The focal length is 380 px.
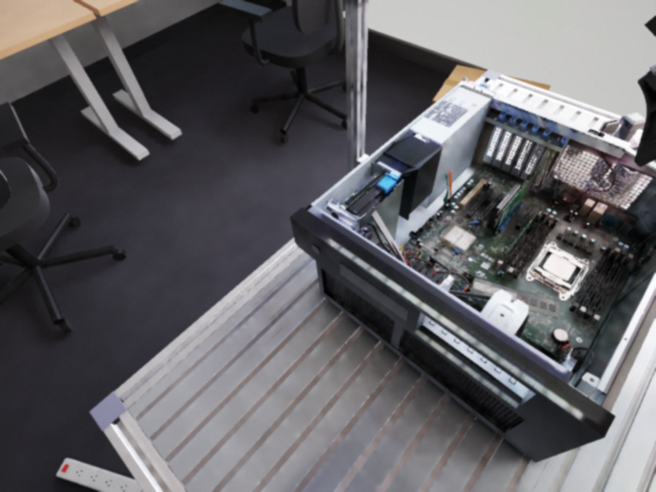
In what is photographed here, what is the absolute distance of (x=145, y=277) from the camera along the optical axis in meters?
1.72

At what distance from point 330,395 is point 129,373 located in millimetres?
1202

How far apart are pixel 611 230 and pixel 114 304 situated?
68.23 inches

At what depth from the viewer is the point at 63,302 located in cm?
166.8

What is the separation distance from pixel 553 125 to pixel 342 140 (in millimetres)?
1593

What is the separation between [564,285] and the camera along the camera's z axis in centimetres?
61.9

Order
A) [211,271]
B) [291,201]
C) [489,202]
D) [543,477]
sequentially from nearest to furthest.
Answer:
1. [543,477]
2. [489,202]
3. [211,271]
4. [291,201]

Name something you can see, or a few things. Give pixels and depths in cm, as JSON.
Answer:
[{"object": "cpu", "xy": [554, 266], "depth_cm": 64.3}, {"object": "expansion card", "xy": [505, 206], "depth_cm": 65.9}]

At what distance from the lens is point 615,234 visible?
0.68 metres

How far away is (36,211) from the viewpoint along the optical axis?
4.367ft

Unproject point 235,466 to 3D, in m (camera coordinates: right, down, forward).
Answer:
(-0.127, 0.303, 0.528)

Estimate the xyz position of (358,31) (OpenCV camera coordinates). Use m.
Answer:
(0.054, -0.379, 0.679)

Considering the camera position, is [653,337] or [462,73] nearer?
[653,337]

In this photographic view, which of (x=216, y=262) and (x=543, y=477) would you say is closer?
(x=543, y=477)

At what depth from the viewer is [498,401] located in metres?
0.48

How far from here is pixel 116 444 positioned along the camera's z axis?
21.49 inches

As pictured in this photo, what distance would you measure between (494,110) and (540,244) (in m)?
0.26

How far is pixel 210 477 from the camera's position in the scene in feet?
1.69
